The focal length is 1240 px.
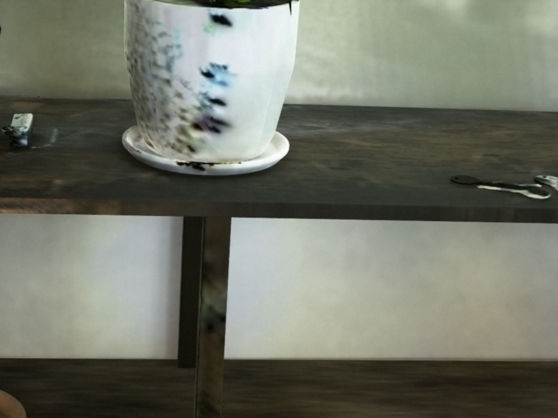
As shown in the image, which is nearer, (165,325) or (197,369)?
(197,369)

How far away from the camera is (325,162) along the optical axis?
1254 millimetres

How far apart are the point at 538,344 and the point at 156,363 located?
501 millimetres

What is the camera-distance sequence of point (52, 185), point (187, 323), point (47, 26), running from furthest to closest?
point (187, 323) → point (47, 26) → point (52, 185)

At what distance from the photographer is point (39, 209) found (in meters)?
1.101

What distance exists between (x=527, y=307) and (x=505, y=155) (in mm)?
361

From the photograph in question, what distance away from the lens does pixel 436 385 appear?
1.538 metres

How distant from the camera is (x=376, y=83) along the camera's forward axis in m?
1.484

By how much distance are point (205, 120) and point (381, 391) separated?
49.9 cm

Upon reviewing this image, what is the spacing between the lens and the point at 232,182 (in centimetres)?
117.4

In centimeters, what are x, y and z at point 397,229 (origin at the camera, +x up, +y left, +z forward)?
(-2.5, -14.8, 155.2)

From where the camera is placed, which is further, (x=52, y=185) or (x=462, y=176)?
(x=462, y=176)

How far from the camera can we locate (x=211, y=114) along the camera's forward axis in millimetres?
1166

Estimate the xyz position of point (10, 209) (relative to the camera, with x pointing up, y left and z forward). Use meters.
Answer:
(0.000, 0.238, 1.098)

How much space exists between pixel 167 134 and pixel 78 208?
13.0 centimetres

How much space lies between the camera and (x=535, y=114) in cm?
149.4

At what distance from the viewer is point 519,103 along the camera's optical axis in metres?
1.518

